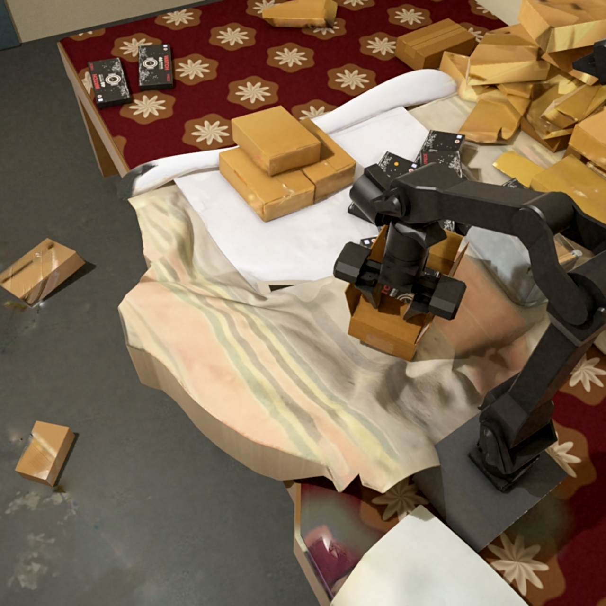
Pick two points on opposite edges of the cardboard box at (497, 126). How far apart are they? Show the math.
Actual span: about 11.6 cm
Edges: (471, 111), (512, 136)
Apparent span = sqrt((512 - 471)^2 + (136 - 111)^2) = 48 px
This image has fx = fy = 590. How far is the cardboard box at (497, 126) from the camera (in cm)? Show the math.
Depth = focal length * actual span / apparent span = 590 * 11.6 / 48 = 142.6 cm
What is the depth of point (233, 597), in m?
1.264
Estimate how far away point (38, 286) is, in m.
1.631
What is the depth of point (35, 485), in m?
1.388
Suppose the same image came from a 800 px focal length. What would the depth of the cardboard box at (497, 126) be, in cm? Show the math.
Depth = focal length * actual span / apparent span = 800 * 11.6 / 48 = 193.3 cm
